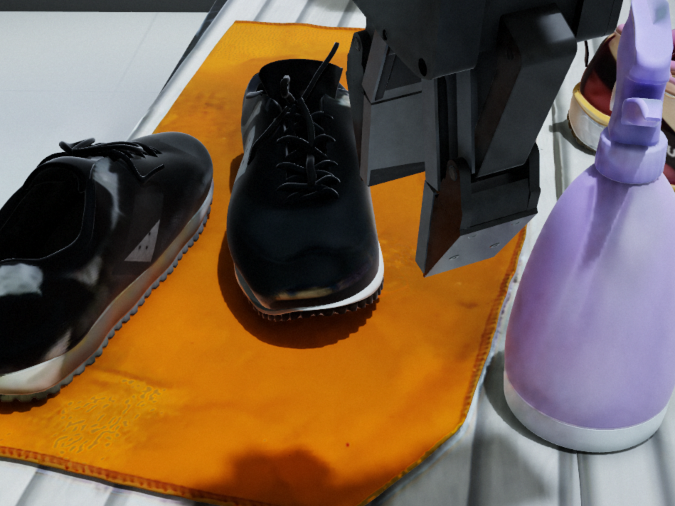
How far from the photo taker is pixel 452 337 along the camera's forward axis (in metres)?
0.566

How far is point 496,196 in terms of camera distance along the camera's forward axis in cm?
28.9

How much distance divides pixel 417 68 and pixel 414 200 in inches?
17.09

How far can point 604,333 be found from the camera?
0.455m

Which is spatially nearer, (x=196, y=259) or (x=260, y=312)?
(x=260, y=312)

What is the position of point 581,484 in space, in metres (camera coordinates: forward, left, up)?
(0.480, -0.116, -0.110)

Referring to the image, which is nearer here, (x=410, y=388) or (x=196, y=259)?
(x=410, y=388)

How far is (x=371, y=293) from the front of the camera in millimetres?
562

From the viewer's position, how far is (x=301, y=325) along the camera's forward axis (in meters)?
0.576

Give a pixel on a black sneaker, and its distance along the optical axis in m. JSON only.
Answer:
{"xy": [94, 259], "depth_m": 0.521}

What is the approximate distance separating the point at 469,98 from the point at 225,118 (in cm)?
54.0

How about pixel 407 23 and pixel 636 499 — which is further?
pixel 636 499

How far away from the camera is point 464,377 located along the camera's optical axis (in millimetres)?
538

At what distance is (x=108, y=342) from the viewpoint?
0.563 m

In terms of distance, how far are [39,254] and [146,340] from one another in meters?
0.093

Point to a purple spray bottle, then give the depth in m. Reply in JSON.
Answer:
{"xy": [577, 331], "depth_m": 0.459}

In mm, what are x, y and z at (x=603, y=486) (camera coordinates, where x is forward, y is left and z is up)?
(478, -126, -111)

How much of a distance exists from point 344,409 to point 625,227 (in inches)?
6.81

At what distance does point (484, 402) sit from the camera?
20.75 inches
